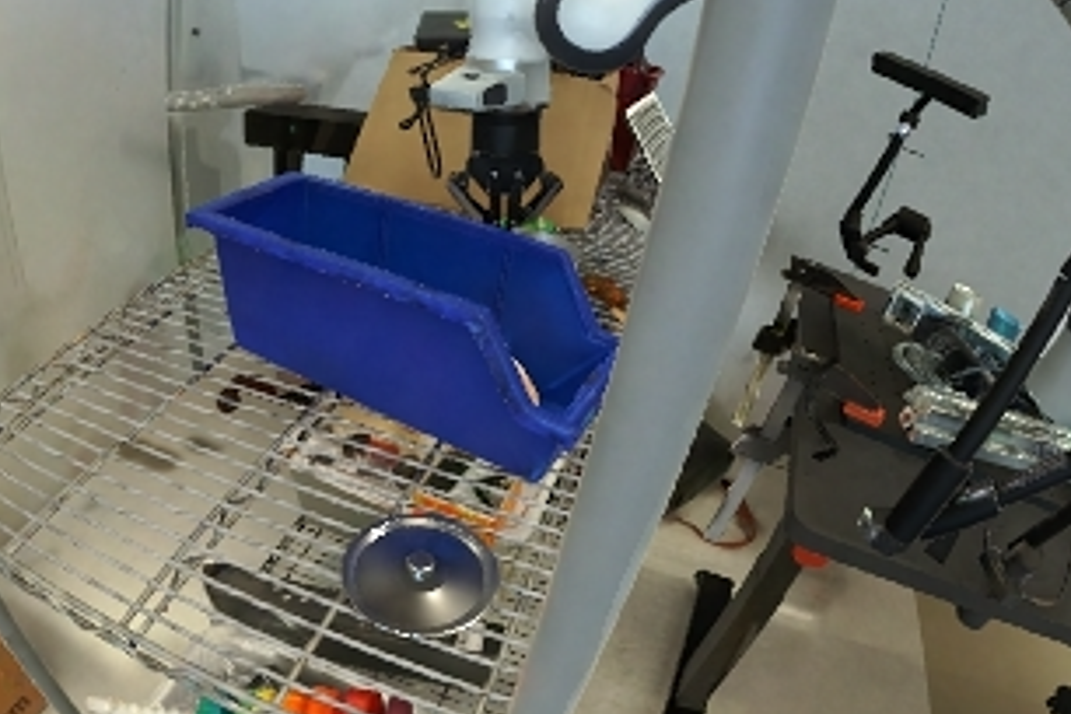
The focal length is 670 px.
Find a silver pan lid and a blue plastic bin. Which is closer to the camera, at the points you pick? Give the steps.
Silver pan lid: pixel (379, 572), depth: about 40.5 cm
Blue plastic bin: pixel (421, 358), depth: about 46.5 cm
Depths: 40.5 < 46.5
Closer to the camera: silver pan lid
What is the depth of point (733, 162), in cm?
11.2
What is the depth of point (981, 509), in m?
0.316
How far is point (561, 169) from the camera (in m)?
0.873
